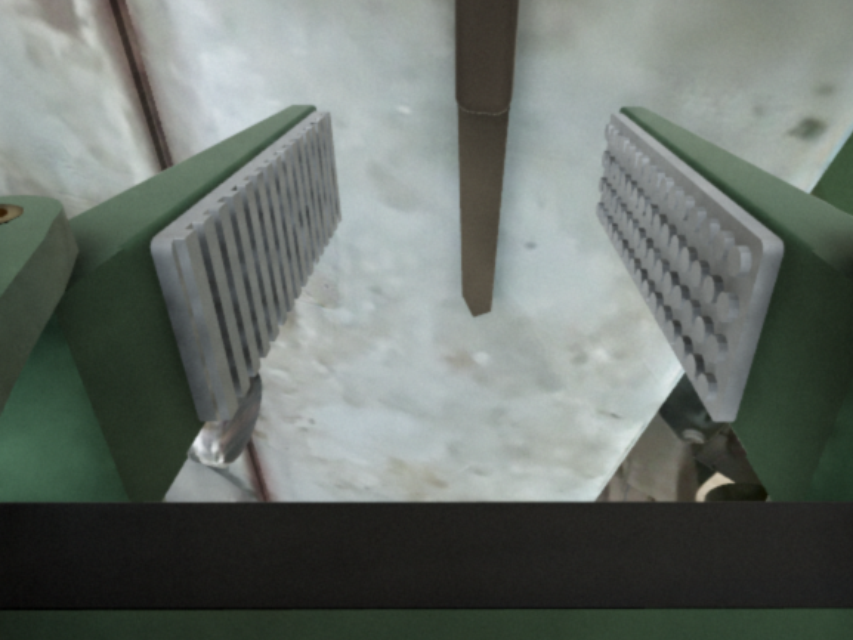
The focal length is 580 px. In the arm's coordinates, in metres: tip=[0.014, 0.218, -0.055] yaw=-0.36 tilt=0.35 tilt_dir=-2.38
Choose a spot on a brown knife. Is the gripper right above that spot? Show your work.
Brown knife: at (484, 147)
Where the gripper would land: (487, 100)
Offset right in the image ≈ -0.002 m
Offset up in the image ≈ -0.016 m
Image right, in the arm's axes = (cos(yaw), sin(yaw)) = (cos(-0.36), sin(-0.36)) = (0.936, -0.352)
Image up, in the arm's axes = (-sin(yaw), cos(yaw)) = (0.352, 0.936)
Move = offset right · image right + offset up · image up = -0.002 · (0.936, -0.352) + (-0.016) · (0.352, 0.936) = (-0.008, -0.014) m
Target = tip + move = (0.014, 0.218) + (-0.008, -0.014) = (0.006, 0.204) m
Length of the move = √((-0.008)² + (-0.014)²) = 0.016 m
Lined up (within 0.02 m)? 0.016 < 0.02, so yes
